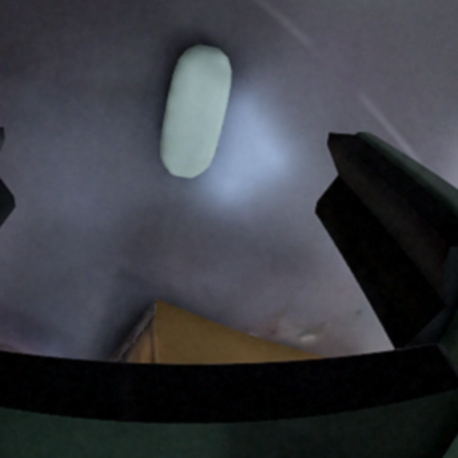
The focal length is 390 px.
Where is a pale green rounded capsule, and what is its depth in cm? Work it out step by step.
Position in the image: (198, 124)
Endpoints: (182, 176), (208, 46)
Size in the image = sqrt((208 - 182)^2 + (176 - 46)^2) = 133 px
Real size: about 5.6 cm
Depth = focal length * real size / size in the image = 390 * 5.6 / 133 = 16.4 cm
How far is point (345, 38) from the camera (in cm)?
15.4
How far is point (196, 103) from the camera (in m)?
0.155
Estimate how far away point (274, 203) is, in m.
0.187
